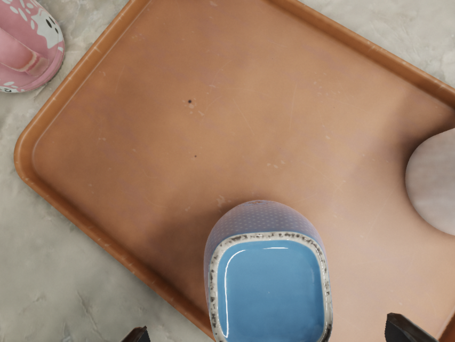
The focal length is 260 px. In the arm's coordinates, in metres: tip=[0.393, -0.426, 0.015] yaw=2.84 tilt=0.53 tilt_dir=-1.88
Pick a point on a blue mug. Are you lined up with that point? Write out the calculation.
Blue mug: pixel (288, 286)
Going straight down, the gripper lands at: (264, 326)
Gap right in the picture ≈ 0.012 m
Gap up in the picture ≈ 0.015 m
Picture right, in the arm's axes = (cos(yaw), sin(yaw)) = (cos(2.84), sin(2.84)) = (-0.955, 0.297)
Picture up, in the arm's axes = (-sin(yaw), cos(yaw)) = (-0.297, -0.955)
Move = gap right · picture right + gap up · picture up = 0.012 · (-0.955, 0.297) + 0.015 · (-0.297, -0.955) = (-0.016, -0.011) m
Target = tip + move = (0.393, -0.426) + (-0.016, -0.011) = (0.377, -0.437) m
Distance to move = √((-0.016)² + (-0.011)²) = 0.019 m
Lined up (within 0.02 m)? 0.019 < 0.02, so yes
